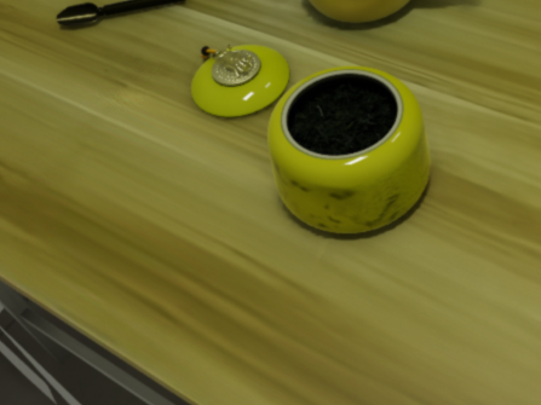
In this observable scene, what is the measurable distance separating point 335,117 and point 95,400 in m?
0.98

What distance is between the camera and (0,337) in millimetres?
1542

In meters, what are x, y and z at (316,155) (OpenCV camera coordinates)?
(0.035, -0.036, 0.566)

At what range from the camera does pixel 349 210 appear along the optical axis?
0.58 m

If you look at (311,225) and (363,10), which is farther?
(363,10)

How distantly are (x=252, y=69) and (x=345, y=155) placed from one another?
20.5cm

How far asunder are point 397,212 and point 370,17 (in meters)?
0.25

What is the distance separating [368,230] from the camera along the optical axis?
1.981ft

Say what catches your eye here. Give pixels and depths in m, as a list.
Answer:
- black tea scoop (67, 17): 0.861 m
- yellow tea caddy lid (216, 88): 0.730 m

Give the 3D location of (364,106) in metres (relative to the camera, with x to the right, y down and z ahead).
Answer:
(0.078, -0.079, 0.617)

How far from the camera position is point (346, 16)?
75.1cm

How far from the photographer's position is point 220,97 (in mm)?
724

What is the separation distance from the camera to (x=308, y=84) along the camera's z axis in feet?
2.02

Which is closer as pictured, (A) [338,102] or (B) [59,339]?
(A) [338,102]

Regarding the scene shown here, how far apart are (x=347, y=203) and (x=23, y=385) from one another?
1.09 m

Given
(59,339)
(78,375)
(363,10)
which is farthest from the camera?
(78,375)

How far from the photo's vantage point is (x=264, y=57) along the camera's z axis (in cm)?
74.3

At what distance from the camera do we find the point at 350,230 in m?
0.60
